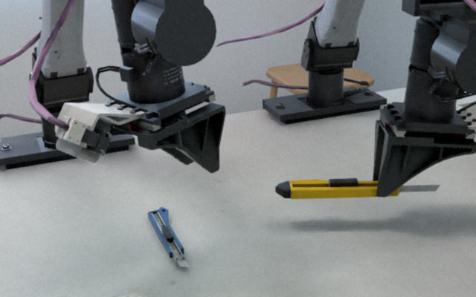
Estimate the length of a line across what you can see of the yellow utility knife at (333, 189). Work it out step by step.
Real span ~ 2.3 cm
Edge pixels: (333, 179), (333, 198)
Span in the image = 198 - 179 = 19 px
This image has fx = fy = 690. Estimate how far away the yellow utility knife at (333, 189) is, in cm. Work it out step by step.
Depth = focal length * real span / span in the image = 690 * 2.3 / 19 = 83.5 cm
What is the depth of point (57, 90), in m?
1.008
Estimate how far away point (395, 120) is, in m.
0.782
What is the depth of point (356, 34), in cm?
112.6
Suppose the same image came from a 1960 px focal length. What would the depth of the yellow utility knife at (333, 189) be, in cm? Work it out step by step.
Depth = focal length * real span / span in the image = 1960 * 2.3 / 19 = 237.3 cm
